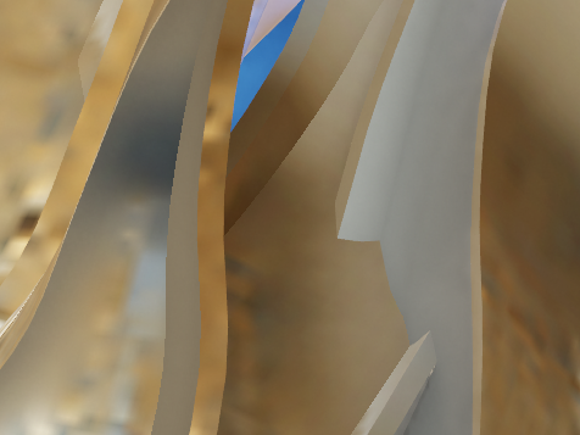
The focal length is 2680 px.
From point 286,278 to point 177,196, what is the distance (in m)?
0.040

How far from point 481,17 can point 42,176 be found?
0.379 feet

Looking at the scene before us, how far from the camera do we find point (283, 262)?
44.6 centimetres

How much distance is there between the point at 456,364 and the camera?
0.411 meters

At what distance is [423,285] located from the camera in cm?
42.9

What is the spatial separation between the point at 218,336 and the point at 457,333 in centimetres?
4.0

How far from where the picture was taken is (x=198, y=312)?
399 millimetres

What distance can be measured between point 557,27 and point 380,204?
0.050m

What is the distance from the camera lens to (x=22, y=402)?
40.9cm

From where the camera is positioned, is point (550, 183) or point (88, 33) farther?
point (550, 183)

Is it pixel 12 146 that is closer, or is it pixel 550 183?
pixel 12 146

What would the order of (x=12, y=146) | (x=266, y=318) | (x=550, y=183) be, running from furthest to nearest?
(x=266, y=318) > (x=550, y=183) > (x=12, y=146)

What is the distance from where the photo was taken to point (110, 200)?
16.28 inches

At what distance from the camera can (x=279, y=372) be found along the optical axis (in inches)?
17.00

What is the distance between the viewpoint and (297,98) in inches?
18.23

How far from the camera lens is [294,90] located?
1.519 ft

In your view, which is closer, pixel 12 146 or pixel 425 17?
pixel 12 146

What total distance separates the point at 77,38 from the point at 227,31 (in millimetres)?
48

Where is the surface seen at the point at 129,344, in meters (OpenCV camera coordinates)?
(-0.024, 0.019, 0.407)

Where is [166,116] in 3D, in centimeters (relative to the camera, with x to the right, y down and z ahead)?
(-1.9, -1.6, 41.6)

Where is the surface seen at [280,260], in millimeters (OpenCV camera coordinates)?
(-2, 7, 446)

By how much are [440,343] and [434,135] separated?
43mm

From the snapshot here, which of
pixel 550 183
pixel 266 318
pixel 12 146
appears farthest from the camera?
pixel 266 318
